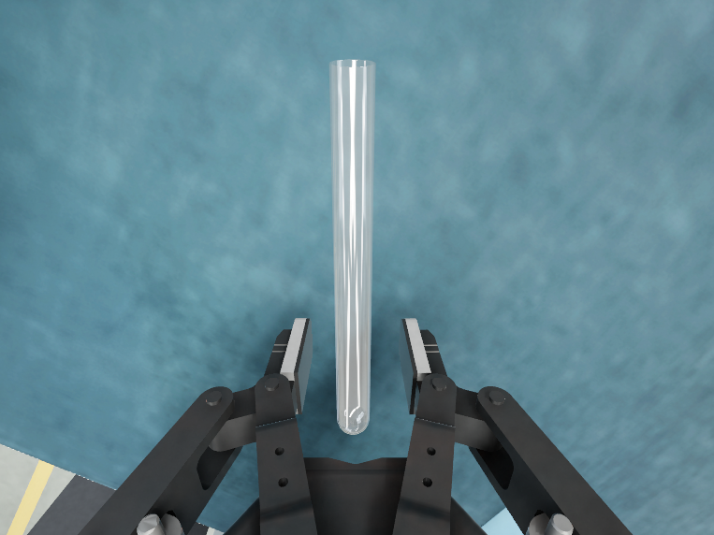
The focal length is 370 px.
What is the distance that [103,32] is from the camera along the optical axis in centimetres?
16.0

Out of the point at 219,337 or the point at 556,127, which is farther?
the point at 219,337

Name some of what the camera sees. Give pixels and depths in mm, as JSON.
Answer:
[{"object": "empty glass test tube", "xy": [354, 390], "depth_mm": 204}]

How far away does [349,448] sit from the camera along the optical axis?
0.808 ft

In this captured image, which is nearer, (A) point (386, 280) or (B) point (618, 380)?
(A) point (386, 280)

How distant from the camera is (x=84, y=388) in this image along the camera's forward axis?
0.228 m

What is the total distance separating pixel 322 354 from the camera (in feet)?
0.721

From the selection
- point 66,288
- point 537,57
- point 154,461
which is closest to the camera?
point 154,461

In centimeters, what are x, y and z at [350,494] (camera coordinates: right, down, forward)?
(-0.2, 6.0, 9.6)

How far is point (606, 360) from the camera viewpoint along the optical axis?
22.2 cm

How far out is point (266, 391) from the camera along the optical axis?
12.6 centimetres

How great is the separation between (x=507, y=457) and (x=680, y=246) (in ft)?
0.525

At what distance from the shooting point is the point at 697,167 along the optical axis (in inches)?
7.16

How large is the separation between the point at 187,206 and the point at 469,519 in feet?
0.581

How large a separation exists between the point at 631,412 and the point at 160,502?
269 mm

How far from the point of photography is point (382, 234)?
19.3 centimetres

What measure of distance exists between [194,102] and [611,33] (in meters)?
0.190

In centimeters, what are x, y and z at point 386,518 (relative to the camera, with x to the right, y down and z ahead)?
(0.7, 6.2, 9.1)
